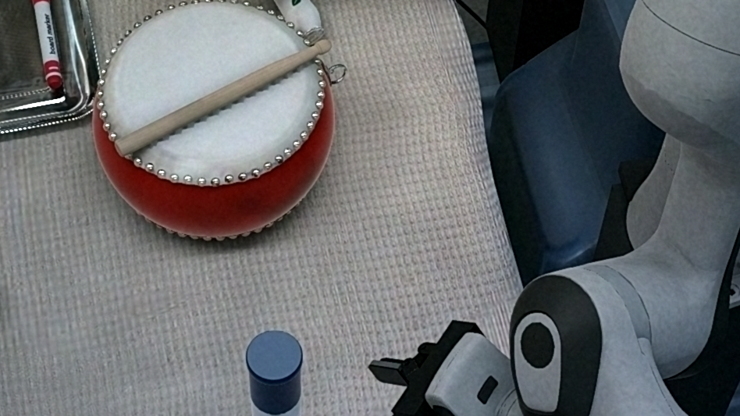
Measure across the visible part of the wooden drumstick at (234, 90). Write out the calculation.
True size ≈ 23.5 cm
Opposite edges: (117, 150), (331, 42)
Apparent size = sqrt((331 - 117)^2 + (150 - 42)^2) = 240 px
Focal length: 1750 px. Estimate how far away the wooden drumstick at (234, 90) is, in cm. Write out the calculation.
Distance = focal length * true size / apparent size = 1750 * 23.5 / 240 = 171.4 cm
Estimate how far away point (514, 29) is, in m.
2.208
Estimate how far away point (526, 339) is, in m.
1.244
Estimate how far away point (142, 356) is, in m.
1.663
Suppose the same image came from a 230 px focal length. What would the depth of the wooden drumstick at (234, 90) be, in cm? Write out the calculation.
Distance = focal length * true size / apparent size = 230 * 23.5 / 240 = 22.5 cm
